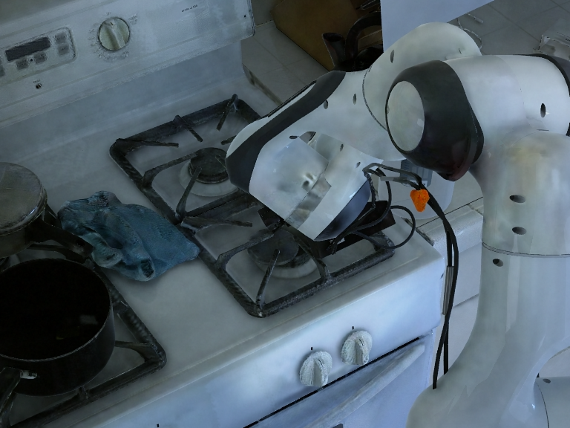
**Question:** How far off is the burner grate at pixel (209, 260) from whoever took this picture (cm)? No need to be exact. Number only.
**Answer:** 182

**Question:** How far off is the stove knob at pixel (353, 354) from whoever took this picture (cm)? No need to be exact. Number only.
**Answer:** 179

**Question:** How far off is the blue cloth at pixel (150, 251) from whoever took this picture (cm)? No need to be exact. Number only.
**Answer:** 181

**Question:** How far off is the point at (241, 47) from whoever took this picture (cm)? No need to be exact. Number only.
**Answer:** 222

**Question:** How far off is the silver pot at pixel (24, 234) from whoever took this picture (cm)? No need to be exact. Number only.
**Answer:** 177

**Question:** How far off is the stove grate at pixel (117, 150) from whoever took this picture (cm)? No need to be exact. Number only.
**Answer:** 200

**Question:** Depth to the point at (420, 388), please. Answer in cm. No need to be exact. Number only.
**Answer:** 201

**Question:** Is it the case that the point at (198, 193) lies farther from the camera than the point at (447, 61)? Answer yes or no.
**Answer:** Yes

